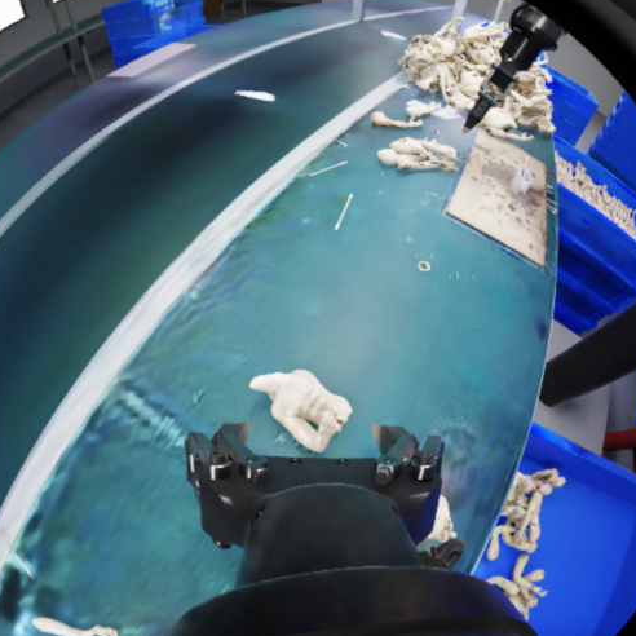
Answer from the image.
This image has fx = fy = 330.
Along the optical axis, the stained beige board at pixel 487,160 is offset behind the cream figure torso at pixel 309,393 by 21.8 cm.
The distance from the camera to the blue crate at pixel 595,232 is 64.6 cm.
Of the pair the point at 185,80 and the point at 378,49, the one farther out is the point at 378,49.
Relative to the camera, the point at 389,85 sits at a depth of 59.6 cm.
